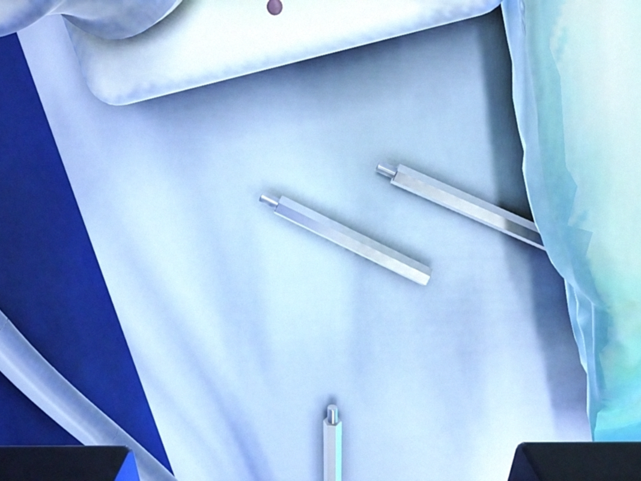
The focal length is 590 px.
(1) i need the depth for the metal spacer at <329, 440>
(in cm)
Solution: about 18.0 centimetres
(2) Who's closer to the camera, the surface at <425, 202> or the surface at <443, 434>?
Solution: the surface at <425, 202>
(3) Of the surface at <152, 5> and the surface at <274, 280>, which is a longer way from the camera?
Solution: the surface at <274, 280>
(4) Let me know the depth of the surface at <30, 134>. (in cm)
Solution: about 15.1 centimetres
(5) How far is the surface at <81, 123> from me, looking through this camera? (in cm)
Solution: about 15.8 centimetres
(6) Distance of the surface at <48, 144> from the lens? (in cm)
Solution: about 15.8 centimetres
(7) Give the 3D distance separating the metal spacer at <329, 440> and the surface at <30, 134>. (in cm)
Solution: about 12.0 centimetres
